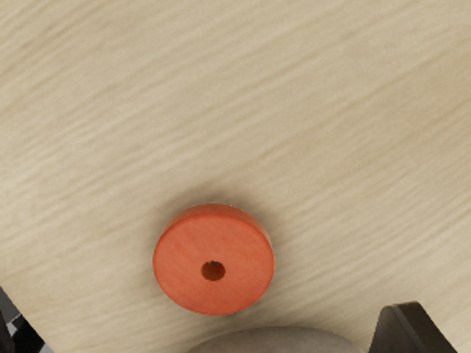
Measured across, the orange ring near [205, 287] comes to 36 mm.
By my estimate, the orange ring near [205, 287] is 102 mm from the camera.
